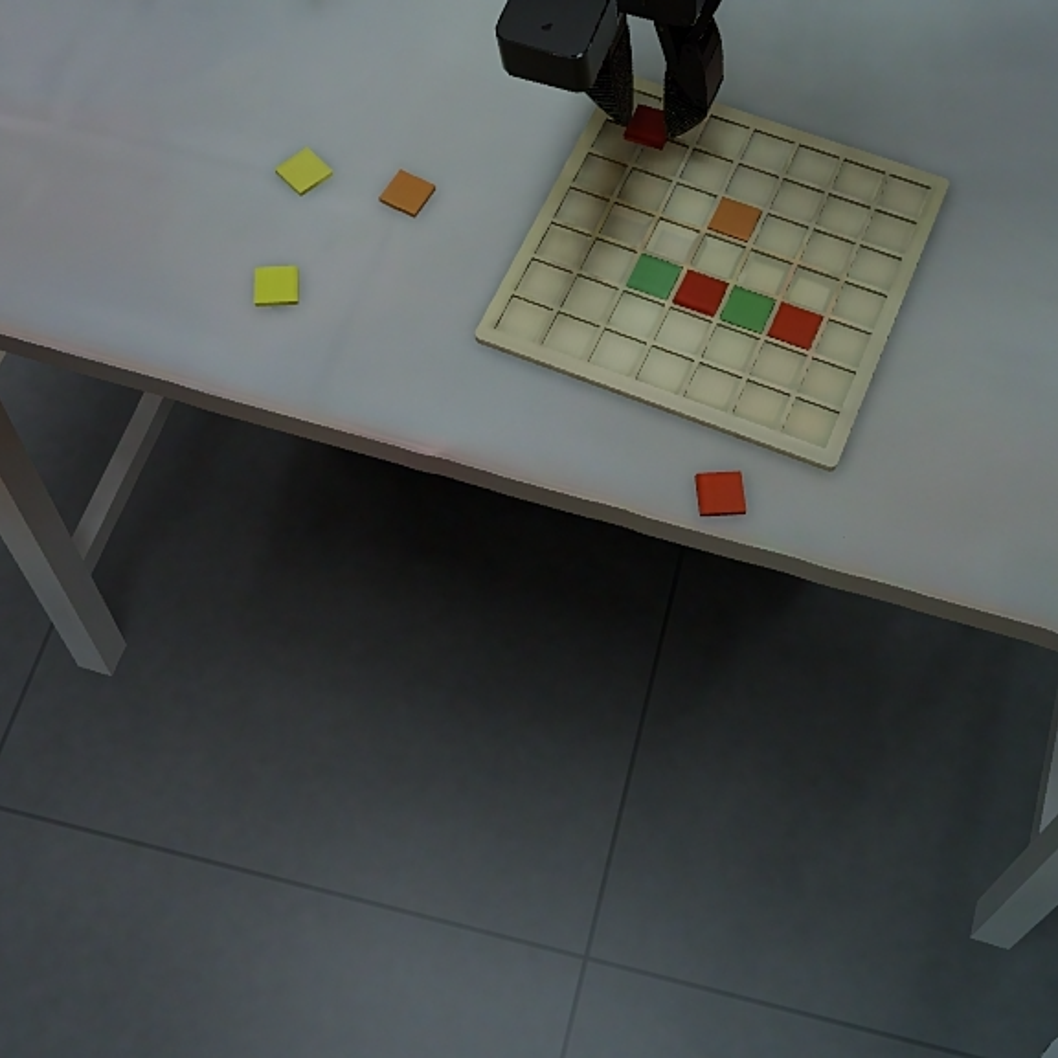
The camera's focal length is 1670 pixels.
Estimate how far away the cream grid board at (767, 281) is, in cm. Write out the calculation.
Actual size ≈ 21.8 cm
Opposite edges: (546, 200), (892, 327)
Apparent size = sqrt((892 - 546)^2 + (327 - 200)^2) = 369 px
Distance = focal length * actual size / apparent size = 1670 * 21.8 / 369 = 98.7 cm
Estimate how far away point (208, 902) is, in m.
1.557
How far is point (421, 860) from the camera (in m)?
1.577
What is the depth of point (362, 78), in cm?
105.4
